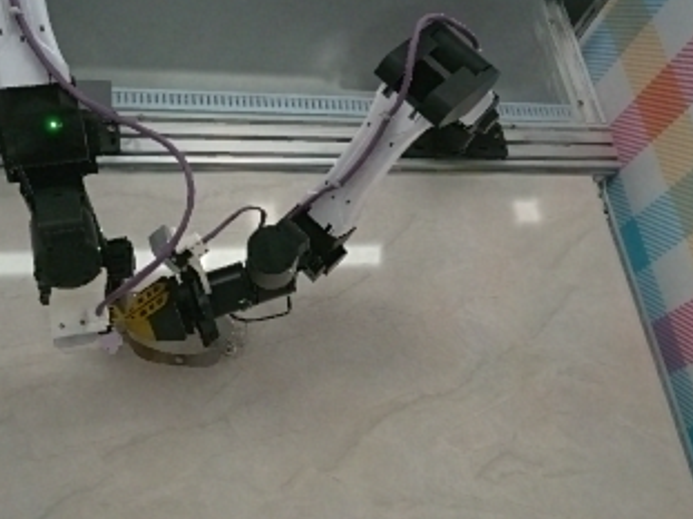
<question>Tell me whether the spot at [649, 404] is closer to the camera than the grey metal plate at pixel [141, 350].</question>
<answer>nope</answer>
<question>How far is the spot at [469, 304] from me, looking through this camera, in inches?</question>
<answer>about 40.6 inches</answer>
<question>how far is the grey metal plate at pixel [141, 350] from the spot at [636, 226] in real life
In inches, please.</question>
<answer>about 33.1 inches</answer>
